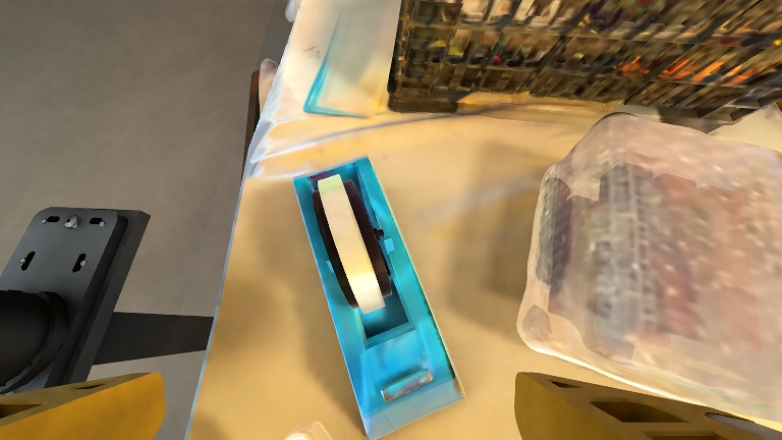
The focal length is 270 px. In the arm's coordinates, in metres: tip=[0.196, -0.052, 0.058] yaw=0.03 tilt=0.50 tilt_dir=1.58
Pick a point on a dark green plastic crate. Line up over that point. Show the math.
Dark green plastic crate: pixel (427, 19)
Spot straight below the gripper: (366, 353)
Error right in the image ≈ 0.043 m
Error up in the image ≈ 0.240 m
Image right, in the arm's axes = (cos(yaw), sin(yaw)) = (cos(0.03), sin(0.03)) = (1.000, 0.030)
Image up, in the arm's axes = (-sin(yaw), cos(yaw)) = (-0.030, 1.000)
Move = error right × image right + error up × image up = 0.043 × (1.000, 0.030) + 0.240 × (-0.030, 1.000) = (0.036, 0.241) m
New position = tip + move = (0.196, -0.052) + (0.036, 0.241) = (0.232, 0.189) m
Distance to move = √(0.036² + 0.241²) = 0.244 m
Lined up before moving (within 0.02 m)? 0.244 ≥ 0.02, so no
